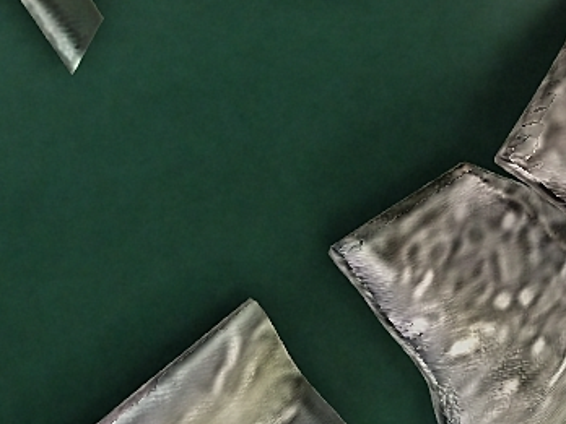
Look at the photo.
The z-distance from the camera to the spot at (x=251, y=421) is 39.4cm.
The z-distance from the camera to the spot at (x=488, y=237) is 38.8cm.
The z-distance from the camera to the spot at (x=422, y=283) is 38.9cm.
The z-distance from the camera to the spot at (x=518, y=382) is 42.7cm.
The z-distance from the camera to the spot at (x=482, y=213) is 38.5cm.
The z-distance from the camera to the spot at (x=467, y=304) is 40.0cm.
